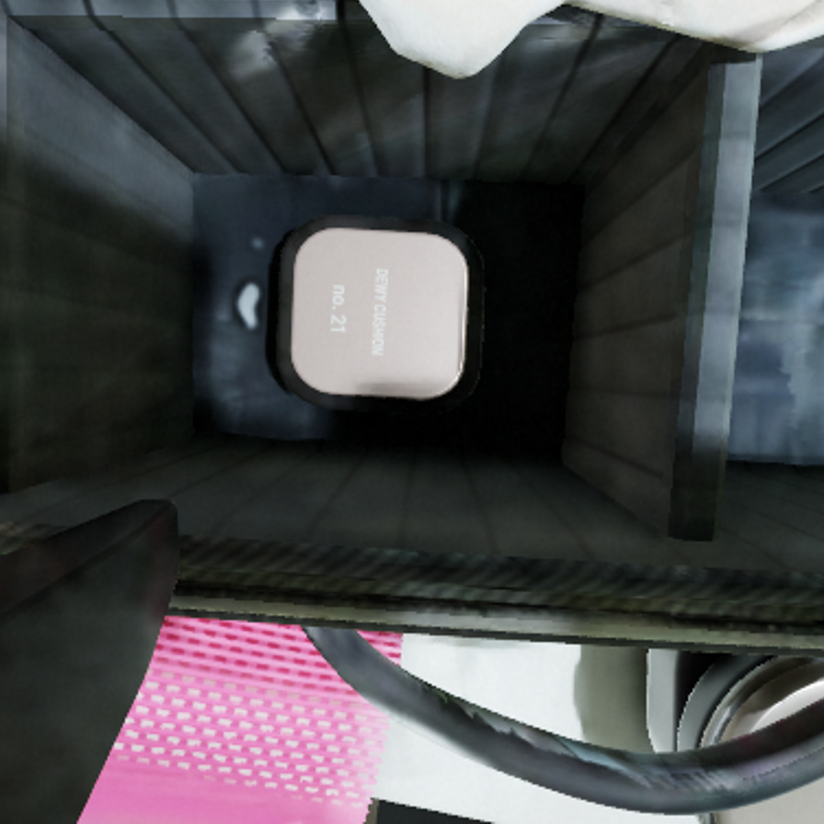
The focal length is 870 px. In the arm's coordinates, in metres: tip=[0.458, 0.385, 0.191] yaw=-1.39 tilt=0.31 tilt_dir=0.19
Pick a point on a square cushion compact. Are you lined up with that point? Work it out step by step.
Square cushion compact: at (417, 323)
Going straight down, the gripper lands at: (462, 444)
Gap right in the picture: about -0.017 m
Gap up in the picture: about 0.038 m
Picture right, in the arm's axes = (cos(yaw), sin(yaw)) = (cos(-1.39), sin(-1.39)) = (0.180, -0.984)
Picture up, in the arm's axes = (-sin(yaw), cos(yaw)) = (0.984, 0.180)
Move = gap right * picture right + gap up * picture up = -0.017 * (0.180, -0.984) + 0.038 * (0.984, 0.180) = (0.034, 0.024) m
Goal = tip + move = (0.458, 0.385) + (0.034, 0.024) = (0.492, 0.409) m
Length of the move = sqrt(0.034^2 + 0.024^2) = 0.042 m
Lined up (within 0.02 m)? 0.042 >= 0.02, so no
